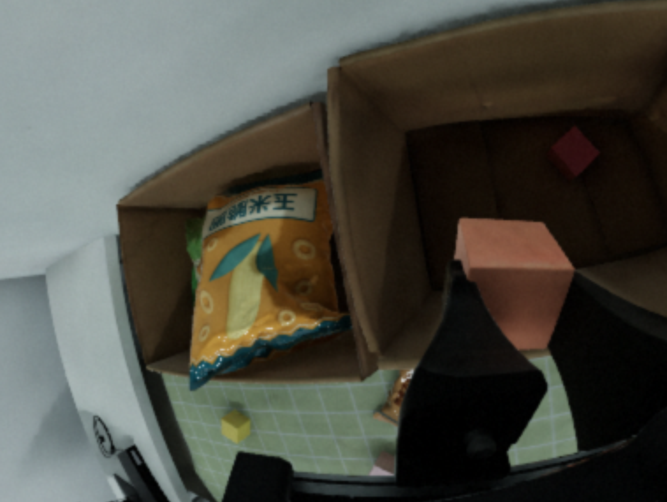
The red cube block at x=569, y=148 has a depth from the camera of twenty-four centimetres.
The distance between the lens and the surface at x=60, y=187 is thirty centimetres.
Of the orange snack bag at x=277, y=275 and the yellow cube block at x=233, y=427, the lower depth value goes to the orange snack bag.
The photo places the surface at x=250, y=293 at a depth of twenty-eight centimetres.
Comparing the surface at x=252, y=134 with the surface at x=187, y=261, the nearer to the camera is the surface at x=252, y=134.
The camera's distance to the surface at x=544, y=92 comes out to twenty-two centimetres.
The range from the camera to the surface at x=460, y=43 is sixteen centimetres.
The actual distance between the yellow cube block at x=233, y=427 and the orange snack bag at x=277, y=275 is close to thirty-two centimetres.
